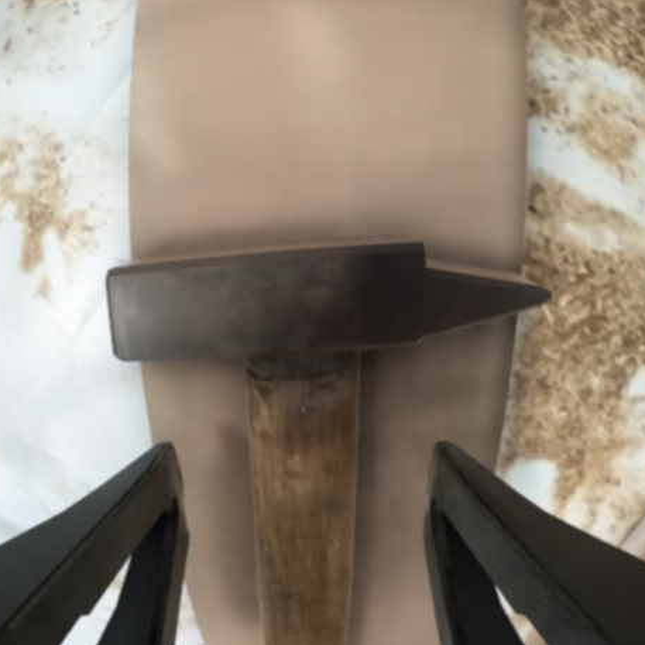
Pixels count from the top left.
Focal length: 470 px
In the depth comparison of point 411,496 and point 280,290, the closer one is point 280,290.
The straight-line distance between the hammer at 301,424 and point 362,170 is 2.4 inches.
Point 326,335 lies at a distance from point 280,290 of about 0.5 inches.
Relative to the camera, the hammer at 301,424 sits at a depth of 4.2 inches.
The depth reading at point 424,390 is 4.9 inches.
